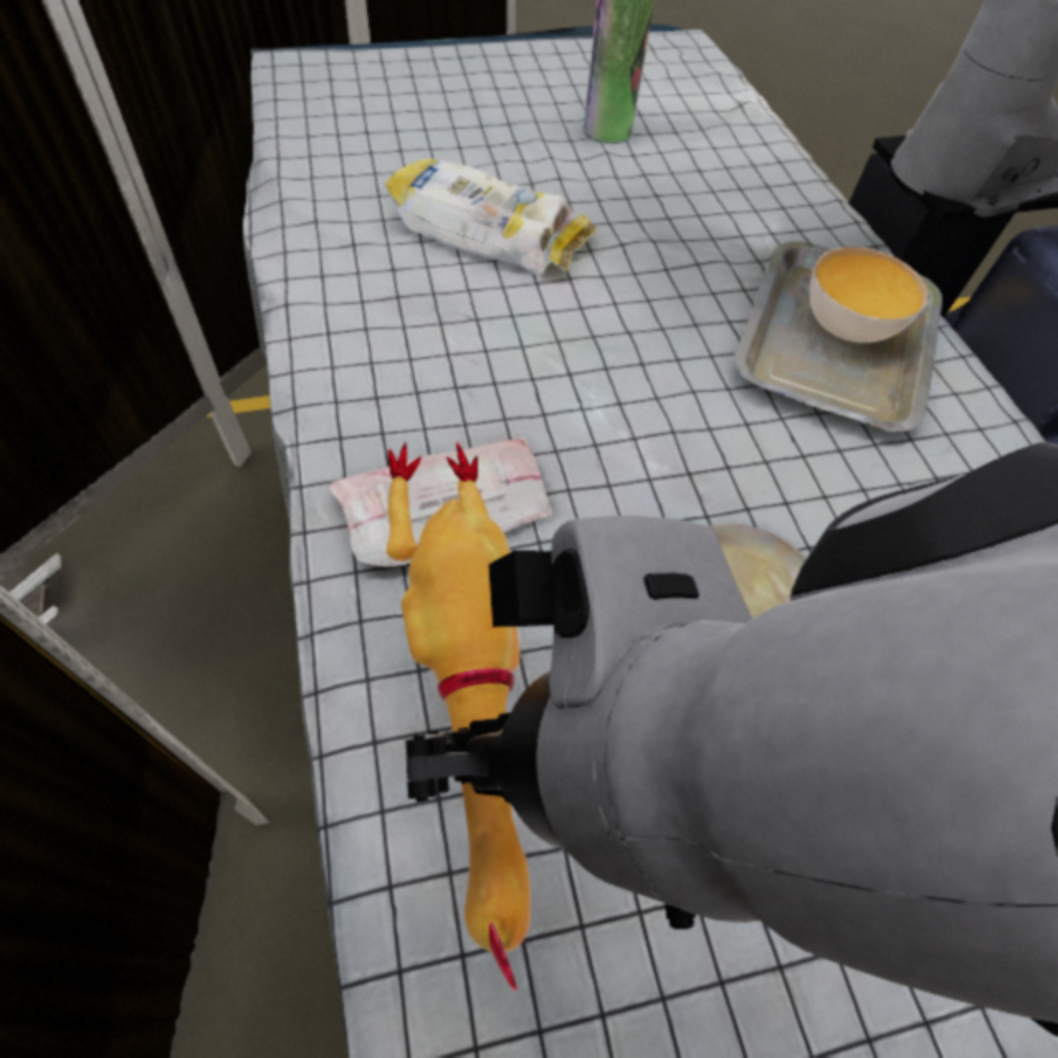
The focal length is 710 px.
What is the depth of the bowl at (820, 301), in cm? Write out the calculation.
Real span ≈ 11.7 cm
Opposite edges: (810, 294), (927, 294)
Span in the image = 927 - 810 = 117 px
Depth = focal length · real span / span in the image = 710 · 11.7 / 117 = 71.0 cm
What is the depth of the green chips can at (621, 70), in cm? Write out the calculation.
Real span ≈ 6.6 cm
Opposite edges: (590, 67), (643, 73)
Span in the image = √((643 - 590)² + (73 - 67)²) = 53 px
Depth = focal length · real span / span in the image = 710 · 6.6 / 53 = 88.4 cm
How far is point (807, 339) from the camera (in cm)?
74.5
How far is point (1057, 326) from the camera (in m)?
0.81
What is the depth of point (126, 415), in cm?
119.5
